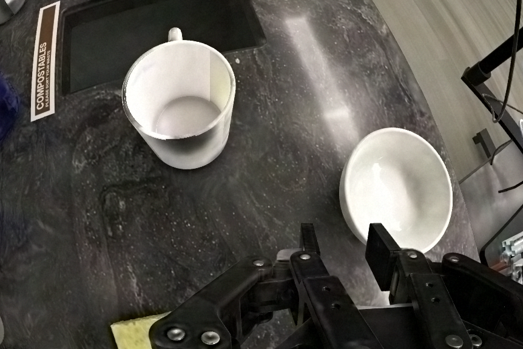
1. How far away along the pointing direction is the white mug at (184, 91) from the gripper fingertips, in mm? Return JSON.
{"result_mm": 132}
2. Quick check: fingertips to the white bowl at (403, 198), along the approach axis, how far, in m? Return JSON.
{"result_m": 0.135}
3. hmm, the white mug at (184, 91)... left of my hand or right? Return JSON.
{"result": "left"}
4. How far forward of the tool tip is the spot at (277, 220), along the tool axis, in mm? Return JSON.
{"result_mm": 111}
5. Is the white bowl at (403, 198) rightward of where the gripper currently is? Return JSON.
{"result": true}
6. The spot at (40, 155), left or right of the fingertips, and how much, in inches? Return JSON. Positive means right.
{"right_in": -11.0}
